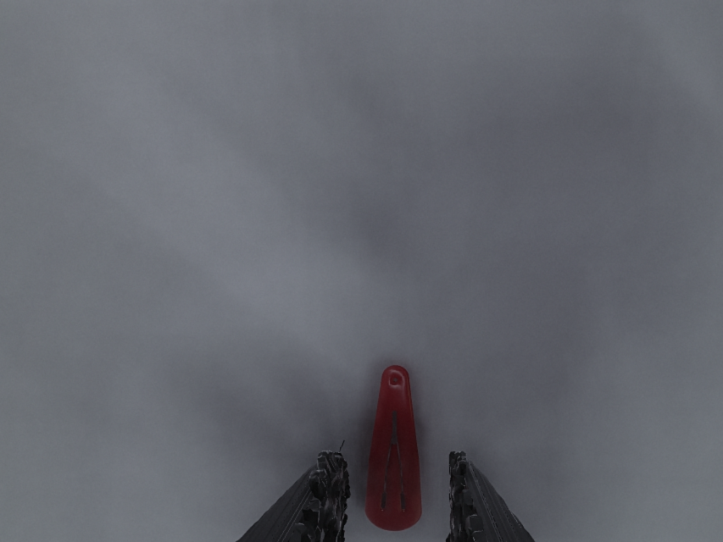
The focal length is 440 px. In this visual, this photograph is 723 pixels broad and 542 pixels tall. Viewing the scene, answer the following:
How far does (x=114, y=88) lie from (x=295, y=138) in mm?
32

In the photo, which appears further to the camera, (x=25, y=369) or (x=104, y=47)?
(x=25, y=369)

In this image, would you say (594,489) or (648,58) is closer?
(648,58)

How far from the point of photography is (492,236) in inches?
3.11

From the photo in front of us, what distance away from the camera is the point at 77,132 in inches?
3.24

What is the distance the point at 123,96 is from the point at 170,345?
49mm

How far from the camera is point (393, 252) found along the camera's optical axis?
3.24 inches

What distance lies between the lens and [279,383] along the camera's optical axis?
9.5 centimetres

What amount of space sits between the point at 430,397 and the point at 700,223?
6.0 cm

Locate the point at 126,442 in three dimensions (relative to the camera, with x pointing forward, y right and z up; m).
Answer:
(0.106, -0.054, -0.040)

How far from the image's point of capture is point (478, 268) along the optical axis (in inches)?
3.20

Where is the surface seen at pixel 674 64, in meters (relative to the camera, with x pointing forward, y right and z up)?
(0.066, 0.050, 0.033)

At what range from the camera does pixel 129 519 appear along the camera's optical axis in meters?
0.115

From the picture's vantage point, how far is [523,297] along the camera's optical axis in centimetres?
8.2

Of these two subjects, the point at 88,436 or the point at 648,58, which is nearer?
the point at 648,58

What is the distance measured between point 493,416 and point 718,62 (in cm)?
7.5

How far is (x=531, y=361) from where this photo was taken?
0.283 ft
